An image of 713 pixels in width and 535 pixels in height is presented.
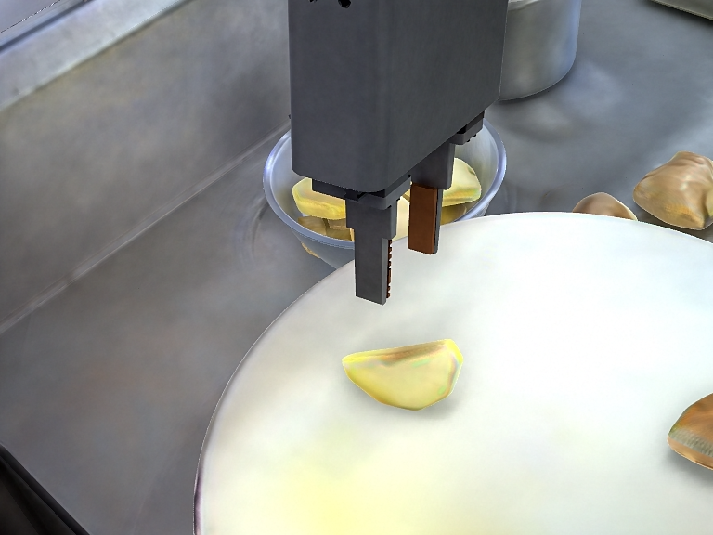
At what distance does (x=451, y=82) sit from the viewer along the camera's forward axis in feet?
1.440

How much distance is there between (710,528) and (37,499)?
41.9 centimetres

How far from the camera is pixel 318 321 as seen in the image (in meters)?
0.596

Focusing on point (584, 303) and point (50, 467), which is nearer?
point (584, 303)

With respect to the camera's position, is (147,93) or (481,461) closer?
(481,461)

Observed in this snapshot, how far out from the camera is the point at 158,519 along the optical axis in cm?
60.6

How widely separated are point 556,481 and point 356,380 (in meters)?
0.123

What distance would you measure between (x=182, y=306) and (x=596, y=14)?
499mm

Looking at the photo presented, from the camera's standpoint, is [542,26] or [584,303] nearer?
[584,303]

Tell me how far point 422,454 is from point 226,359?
0.710ft

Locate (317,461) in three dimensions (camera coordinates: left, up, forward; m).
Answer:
(0.021, -0.104, 0.524)

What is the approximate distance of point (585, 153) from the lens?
798mm

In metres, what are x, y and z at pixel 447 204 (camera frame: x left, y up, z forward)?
(-0.068, 0.046, 0.725)

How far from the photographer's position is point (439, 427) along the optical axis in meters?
0.530

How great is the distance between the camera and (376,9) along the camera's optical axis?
0.366 meters

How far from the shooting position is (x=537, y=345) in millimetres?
561

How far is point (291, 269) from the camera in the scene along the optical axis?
74.7 cm

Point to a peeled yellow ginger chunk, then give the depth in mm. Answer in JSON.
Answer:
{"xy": [420, 376], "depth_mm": 522}
